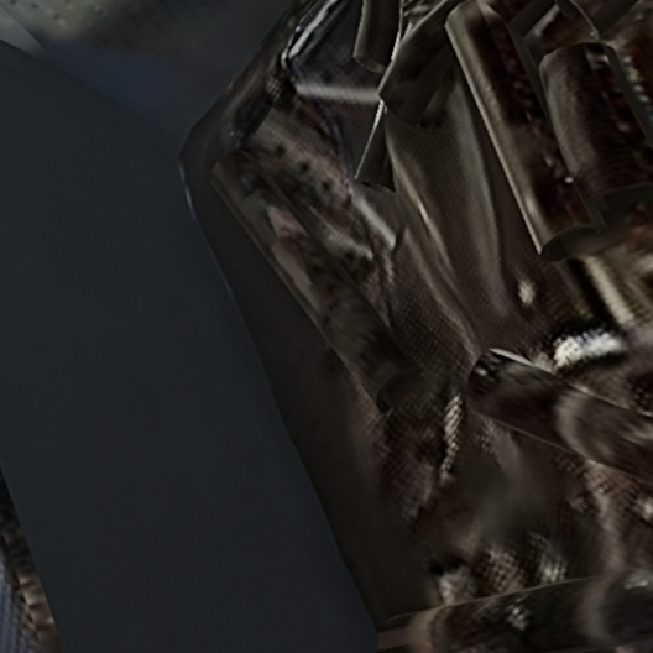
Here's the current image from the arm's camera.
> whether point 21,87 is farther from the viewer than point 630,531
Answer yes or no.
yes
> How far is point 114,276 away from point 152,596 (metres)? Number only.
0.102
> Say whether point 233,370 sits closer to the lens than point 600,564 does. Answer yes or no.
no
> Can you tell how far point 114,276 is from the camera (metres)? Number only.
0.360
